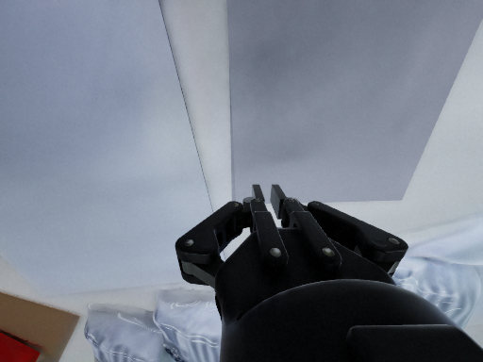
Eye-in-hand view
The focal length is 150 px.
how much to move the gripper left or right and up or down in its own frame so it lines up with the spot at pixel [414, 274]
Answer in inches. 12.5 in to the right; 8.1 in down
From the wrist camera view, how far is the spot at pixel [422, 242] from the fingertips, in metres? 0.430 m
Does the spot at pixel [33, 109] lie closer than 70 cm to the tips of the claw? yes
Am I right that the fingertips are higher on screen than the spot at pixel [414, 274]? yes
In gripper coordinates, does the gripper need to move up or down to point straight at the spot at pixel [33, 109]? up
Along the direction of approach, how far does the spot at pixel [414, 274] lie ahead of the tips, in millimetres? 42 mm
